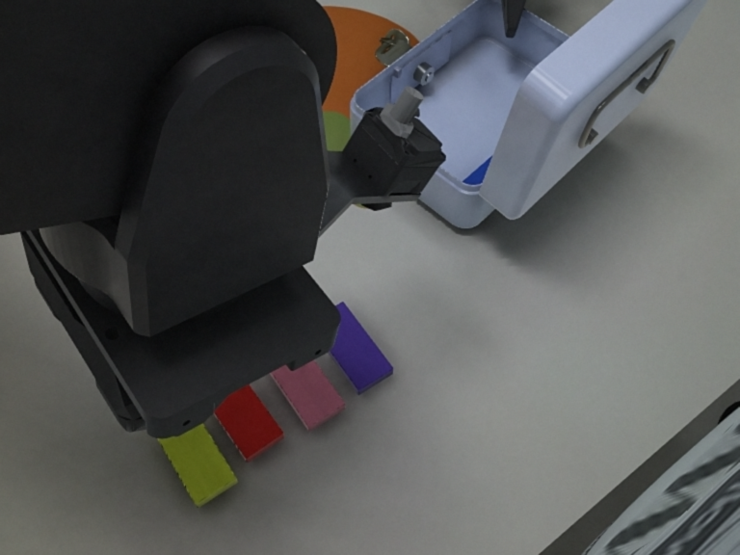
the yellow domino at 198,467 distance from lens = 35.4 centimetres
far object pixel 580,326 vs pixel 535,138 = pixel 580,326
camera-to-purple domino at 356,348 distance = 38.6 centimetres
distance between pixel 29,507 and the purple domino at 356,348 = 16.3 centimetres
